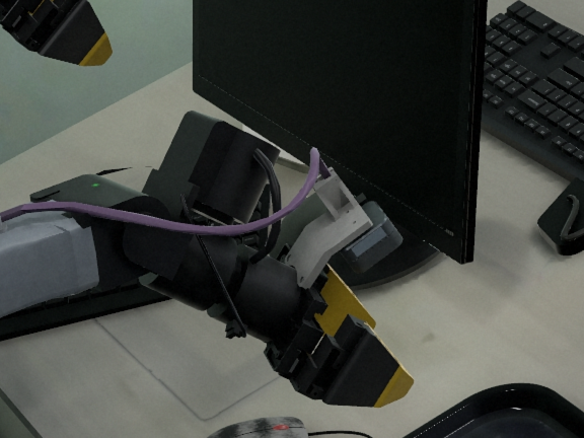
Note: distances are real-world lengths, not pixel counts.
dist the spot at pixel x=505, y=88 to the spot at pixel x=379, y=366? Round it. Approximately 0.7 m.
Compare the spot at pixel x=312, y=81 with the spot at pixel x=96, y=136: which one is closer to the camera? The spot at pixel x=312, y=81.
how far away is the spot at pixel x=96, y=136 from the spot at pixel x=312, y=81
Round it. Approximately 0.5 m.
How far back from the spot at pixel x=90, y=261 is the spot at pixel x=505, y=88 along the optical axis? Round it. Approximately 0.8 m.
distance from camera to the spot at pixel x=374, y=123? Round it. Approximately 2.0 m.
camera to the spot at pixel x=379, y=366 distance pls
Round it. Approximately 1.6 m.
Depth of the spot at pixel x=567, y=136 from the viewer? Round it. Approximately 2.2 m.
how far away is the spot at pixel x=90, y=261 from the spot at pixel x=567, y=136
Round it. Approximately 0.8 m.
